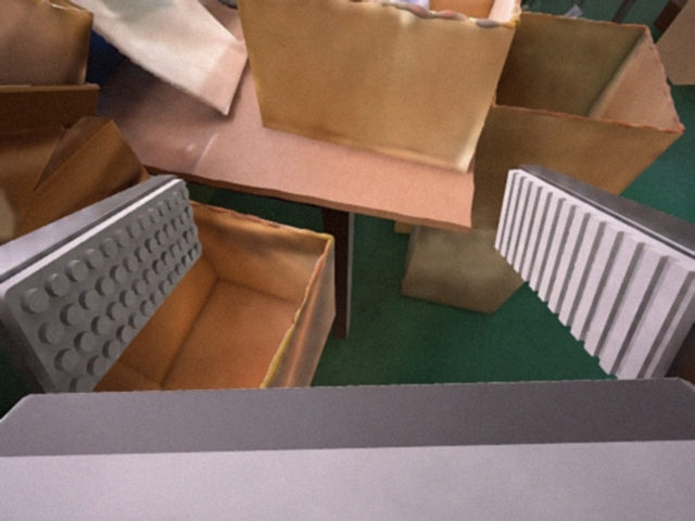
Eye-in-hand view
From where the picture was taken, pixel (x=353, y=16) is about 36.8 centimeters away.
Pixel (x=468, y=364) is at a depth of 107.9 centimeters.
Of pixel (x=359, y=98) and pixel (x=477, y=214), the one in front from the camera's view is pixel (x=359, y=98).
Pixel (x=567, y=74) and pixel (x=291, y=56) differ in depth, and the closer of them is pixel (x=291, y=56).
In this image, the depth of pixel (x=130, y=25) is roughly 46.1 centimeters.
